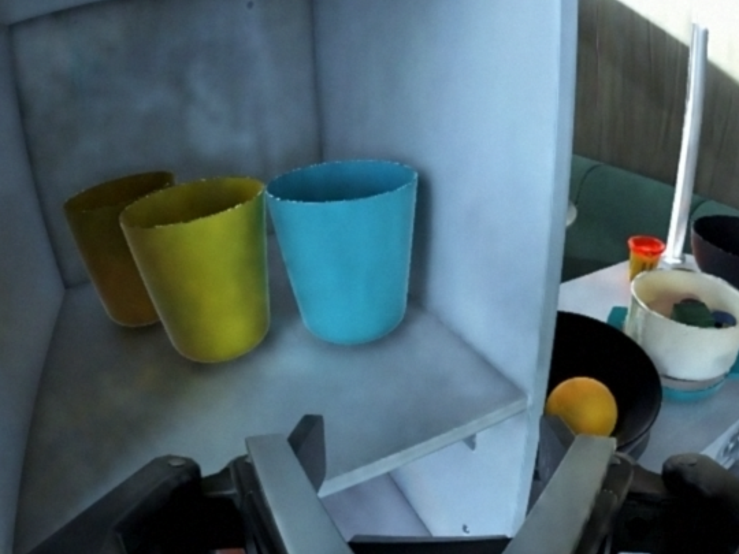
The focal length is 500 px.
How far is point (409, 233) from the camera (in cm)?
24.6
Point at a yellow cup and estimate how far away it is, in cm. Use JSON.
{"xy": [192, 245], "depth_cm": 20.2}
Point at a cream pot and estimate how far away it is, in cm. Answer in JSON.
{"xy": [708, 354], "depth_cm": 39.6}
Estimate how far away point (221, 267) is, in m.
0.21
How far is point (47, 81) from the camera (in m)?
0.26
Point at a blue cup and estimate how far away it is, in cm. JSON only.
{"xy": [363, 220], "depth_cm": 21.7}
